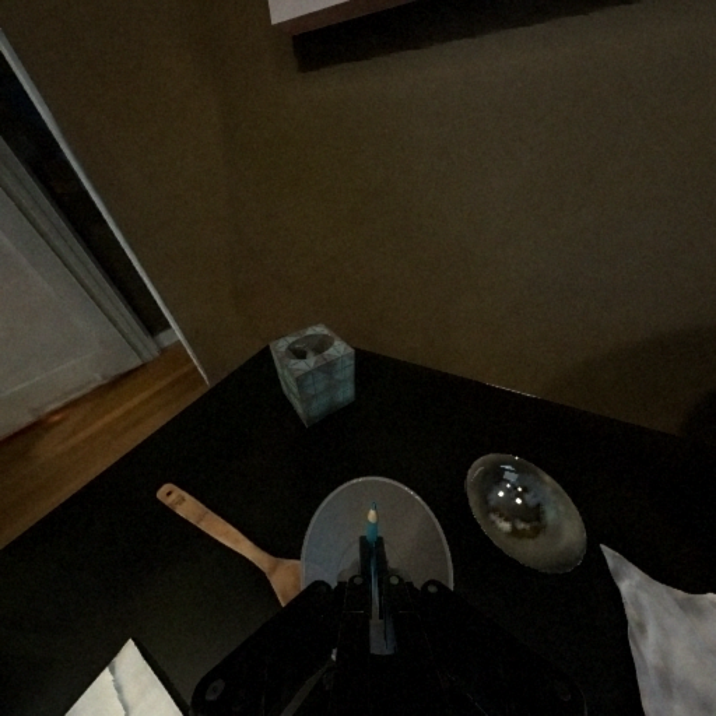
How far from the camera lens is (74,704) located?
204mm

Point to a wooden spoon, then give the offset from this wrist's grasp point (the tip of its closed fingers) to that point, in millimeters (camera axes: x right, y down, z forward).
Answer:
(220,529), offset (-190, 89, 140)

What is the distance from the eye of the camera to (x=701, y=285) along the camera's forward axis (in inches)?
11.65

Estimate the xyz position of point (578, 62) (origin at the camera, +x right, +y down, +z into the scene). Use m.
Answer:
(0.234, -0.314, 0.243)

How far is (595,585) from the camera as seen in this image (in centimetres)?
26.1

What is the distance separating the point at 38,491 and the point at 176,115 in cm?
162.6

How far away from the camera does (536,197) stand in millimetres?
315

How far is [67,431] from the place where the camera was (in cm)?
126.7

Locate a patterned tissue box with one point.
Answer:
(299,376)

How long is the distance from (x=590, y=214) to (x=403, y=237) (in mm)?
253

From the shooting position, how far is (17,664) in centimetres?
22.3

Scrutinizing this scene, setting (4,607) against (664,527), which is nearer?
(4,607)

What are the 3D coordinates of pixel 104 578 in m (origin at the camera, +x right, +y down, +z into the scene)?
(-0.299, 0.260, 0.270)

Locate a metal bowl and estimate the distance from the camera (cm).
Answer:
(541, 540), 28.0 cm

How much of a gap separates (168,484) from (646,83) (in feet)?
2.47

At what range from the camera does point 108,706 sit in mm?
203

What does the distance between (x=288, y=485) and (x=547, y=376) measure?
0.51 metres

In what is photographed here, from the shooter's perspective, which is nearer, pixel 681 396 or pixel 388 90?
pixel 388 90

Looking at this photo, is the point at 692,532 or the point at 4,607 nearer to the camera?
the point at 4,607

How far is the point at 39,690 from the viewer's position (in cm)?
21.2
